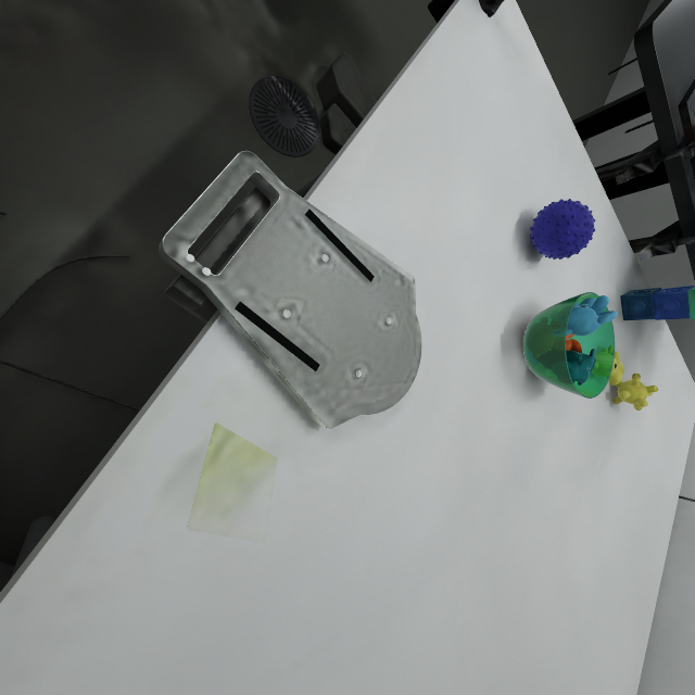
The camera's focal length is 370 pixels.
Prompt: camera to the dark blue cube at (640, 303) distance pls
[A] 0.755 m [B] 1.476 m
Response: A

Prompt: Could you estimate how much farther the purple ball at (573, 230) is from the camera than the sticky note at (230, 492)?
[A] 0.124 m [B] 0.194 m
Response: B

Prompt: Does the camera see the grey slab at (307, 263) from a shorter distance than the spot at pixel (439, 427)?
[A] No [B] Yes
Response: B

